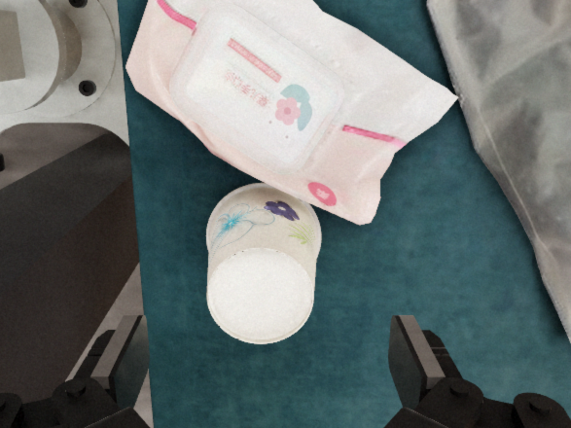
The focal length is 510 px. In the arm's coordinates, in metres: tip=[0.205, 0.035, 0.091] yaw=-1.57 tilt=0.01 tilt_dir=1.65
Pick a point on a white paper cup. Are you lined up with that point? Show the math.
White paper cup: at (241, 227)
Spot straight below the gripper: (270, 258)
Error right in the picture ≈ -0.015 m
Error up in the picture ≈ 0.008 m
Picture right, in the arm's axes = (cos(yaw), sin(yaw)) = (cos(-1.57), sin(-1.57)) = (0.001, -1.000)
Picture up, in the arm's axes = (-sin(yaw), cos(yaw)) = (1.000, 0.001)
Move = error right × picture right + error up × picture up = -0.015 × (0.001, -1.000) + 0.008 × (1.000, 0.001) = (0.008, 0.015) m
Target = tip + move = (0.205, 0.035) + (0.008, 0.015) = (0.213, 0.050) m
Length of the move = √(0.008² + 0.015²) = 0.017 m
Lined up (within 0.02 m)? 0.017 < 0.02, so yes
